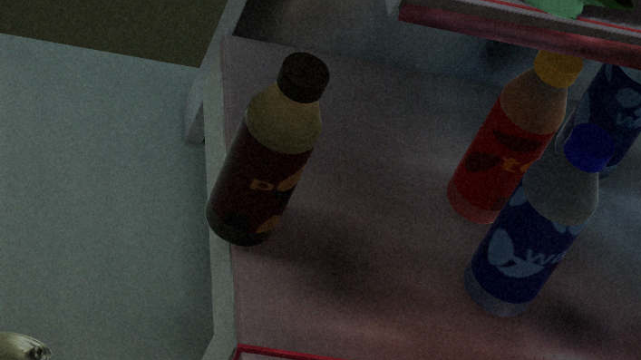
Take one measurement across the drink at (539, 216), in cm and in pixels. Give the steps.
True size ≈ 6.8 cm
Opposite edges: (509, 196), (574, 240)
Size in the image = sqrt((574 - 509)^2 + (240 - 196)^2) = 78 px
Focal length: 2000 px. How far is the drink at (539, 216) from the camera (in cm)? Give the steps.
Depth = focal length * true size / size in the image = 2000 * 6.8 / 78 = 174.4 cm
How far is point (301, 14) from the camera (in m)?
1.886
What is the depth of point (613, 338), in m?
1.848
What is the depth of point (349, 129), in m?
1.881
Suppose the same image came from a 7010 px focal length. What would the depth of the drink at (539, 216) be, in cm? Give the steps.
Depth = focal length * true size / size in the image = 7010 * 6.8 / 78 = 611.1 cm
